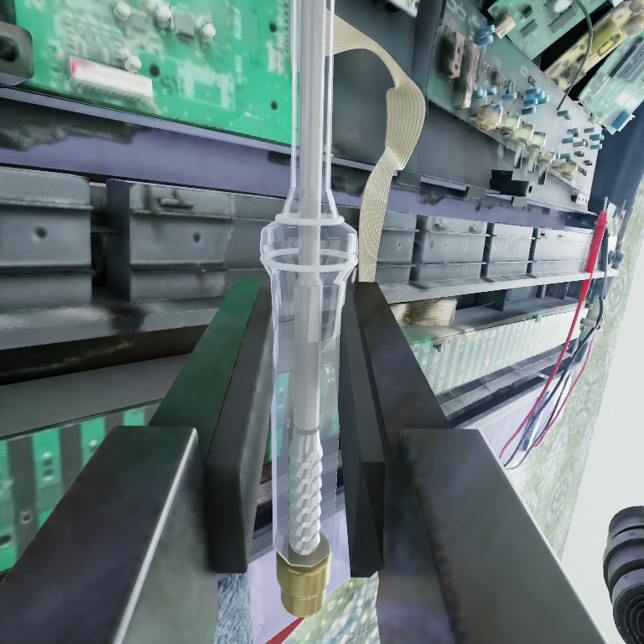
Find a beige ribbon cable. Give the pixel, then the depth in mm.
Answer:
(408,101), 244 mm

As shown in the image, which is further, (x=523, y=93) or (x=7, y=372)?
(x=523, y=93)

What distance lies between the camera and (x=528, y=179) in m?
0.436

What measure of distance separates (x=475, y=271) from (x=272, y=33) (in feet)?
0.684

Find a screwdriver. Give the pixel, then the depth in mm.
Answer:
[307,239], 57 mm

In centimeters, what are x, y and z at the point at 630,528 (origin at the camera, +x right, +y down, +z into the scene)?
(30.5, 20.4, 42.6)

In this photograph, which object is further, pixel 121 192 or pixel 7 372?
pixel 7 372

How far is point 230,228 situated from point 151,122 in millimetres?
60

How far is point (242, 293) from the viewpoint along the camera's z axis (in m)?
0.069

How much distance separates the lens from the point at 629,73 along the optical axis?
456 mm

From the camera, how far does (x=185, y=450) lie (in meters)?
0.032

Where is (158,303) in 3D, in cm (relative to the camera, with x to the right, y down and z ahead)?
(-6.0, -0.7, 15.9)

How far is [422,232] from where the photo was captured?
0.270 m

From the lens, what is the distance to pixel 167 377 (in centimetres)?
19.6

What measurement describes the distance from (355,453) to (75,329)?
123 mm

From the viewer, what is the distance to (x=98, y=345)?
20.1cm

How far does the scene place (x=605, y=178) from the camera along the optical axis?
0.588 m

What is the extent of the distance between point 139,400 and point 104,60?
0.416 ft

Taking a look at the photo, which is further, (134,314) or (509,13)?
(509,13)
